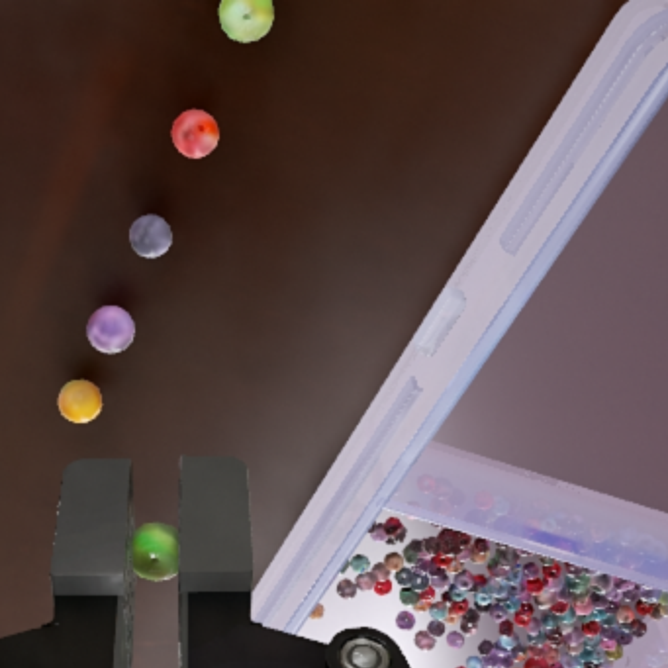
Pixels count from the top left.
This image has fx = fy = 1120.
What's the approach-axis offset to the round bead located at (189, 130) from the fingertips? 2.9 cm
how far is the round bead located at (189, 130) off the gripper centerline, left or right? right: 0.4 cm
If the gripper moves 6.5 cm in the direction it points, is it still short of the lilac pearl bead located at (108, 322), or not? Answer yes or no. no
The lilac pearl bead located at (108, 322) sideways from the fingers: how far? left: 0.7 cm
